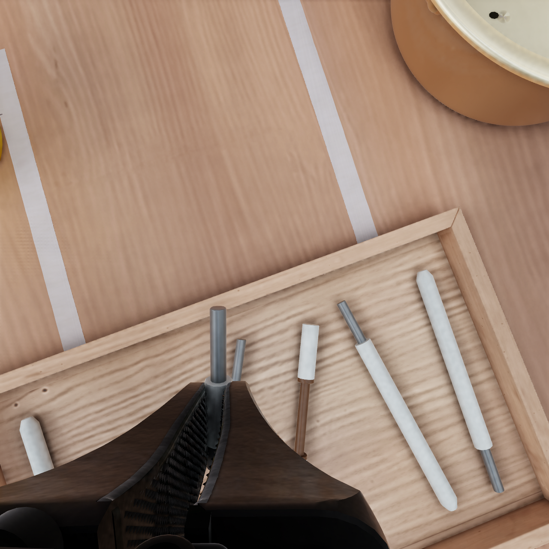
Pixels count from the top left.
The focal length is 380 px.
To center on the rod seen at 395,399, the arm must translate right.
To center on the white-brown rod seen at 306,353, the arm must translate right.
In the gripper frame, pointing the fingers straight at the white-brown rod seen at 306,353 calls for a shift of 0.034 meters to the right and 0.012 meters down.
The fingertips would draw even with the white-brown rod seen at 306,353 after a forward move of 0.063 meters.
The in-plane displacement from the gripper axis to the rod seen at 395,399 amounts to 0.076 meters to the right and 0.033 meters down.
